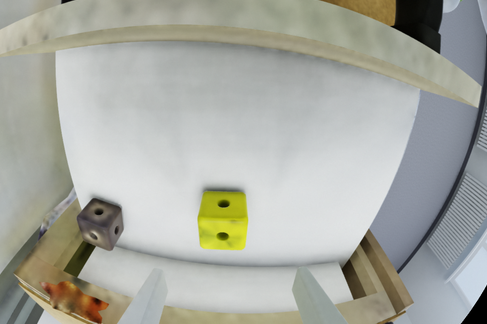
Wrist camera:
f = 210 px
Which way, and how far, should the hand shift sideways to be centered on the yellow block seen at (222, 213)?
left by 0.2 inches

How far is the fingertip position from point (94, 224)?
approximately 5.0 inches

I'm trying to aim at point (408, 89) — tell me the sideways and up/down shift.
right by 6.1 inches; up by 4.2 inches

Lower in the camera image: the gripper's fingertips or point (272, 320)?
point (272, 320)

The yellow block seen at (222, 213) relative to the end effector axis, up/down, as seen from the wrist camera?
up by 0.5 inches

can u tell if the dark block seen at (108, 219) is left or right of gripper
left

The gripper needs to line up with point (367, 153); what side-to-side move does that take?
right by 4.7 inches

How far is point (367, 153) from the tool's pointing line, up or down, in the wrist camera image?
up by 2.0 inches

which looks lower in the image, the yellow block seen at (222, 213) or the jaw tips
the jaw tips

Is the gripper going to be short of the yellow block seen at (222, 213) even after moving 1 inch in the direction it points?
yes

